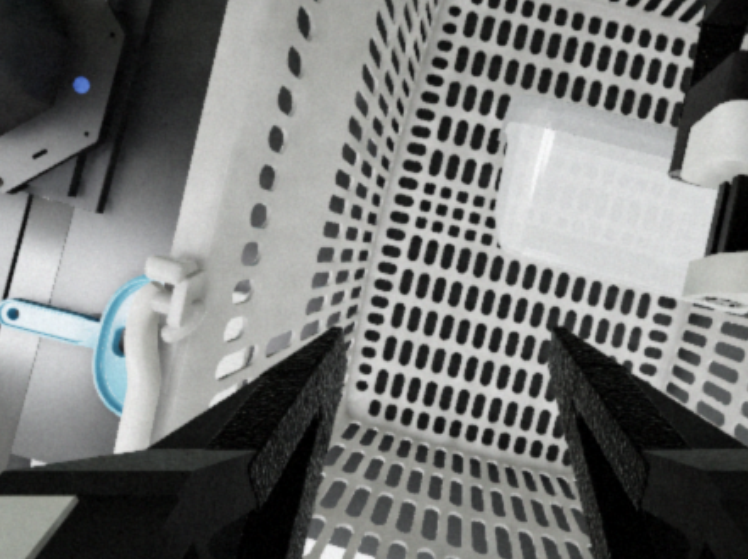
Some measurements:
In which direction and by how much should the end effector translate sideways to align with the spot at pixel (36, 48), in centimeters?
29.5 centimeters left
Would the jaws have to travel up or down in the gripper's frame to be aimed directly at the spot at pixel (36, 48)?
up
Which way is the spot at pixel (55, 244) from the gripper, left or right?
left
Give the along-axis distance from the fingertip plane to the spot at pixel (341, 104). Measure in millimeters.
~163 millimeters
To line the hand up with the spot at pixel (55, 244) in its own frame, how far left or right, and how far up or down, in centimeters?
32.5 centimeters left; 7.3 centimeters down
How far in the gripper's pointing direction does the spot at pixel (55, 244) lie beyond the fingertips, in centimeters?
~26.7 centimeters
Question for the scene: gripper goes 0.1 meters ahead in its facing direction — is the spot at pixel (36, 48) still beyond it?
yes
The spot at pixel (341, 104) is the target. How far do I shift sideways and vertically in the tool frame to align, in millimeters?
56 millimeters left; 50 millimeters up
